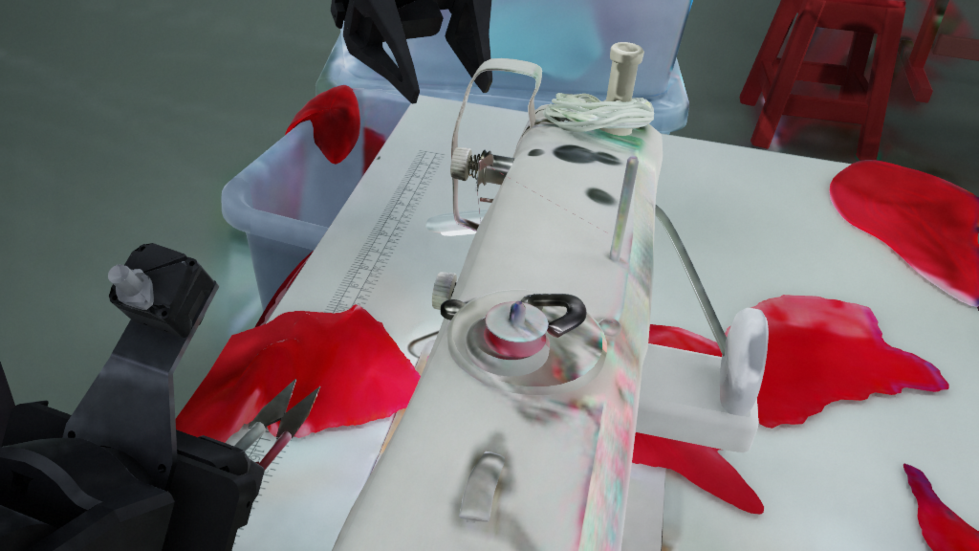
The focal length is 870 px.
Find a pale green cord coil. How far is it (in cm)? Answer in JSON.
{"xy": [603, 114], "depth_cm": 42.3}
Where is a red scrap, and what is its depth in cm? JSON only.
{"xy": [928, 237], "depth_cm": 79.8}
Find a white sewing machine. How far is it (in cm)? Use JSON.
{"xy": [572, 335], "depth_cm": 30.6}
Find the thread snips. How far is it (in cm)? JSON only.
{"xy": [271, 408], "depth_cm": 46.6}
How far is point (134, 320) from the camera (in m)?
0.330
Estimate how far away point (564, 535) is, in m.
0.239
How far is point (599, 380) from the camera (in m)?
0.293
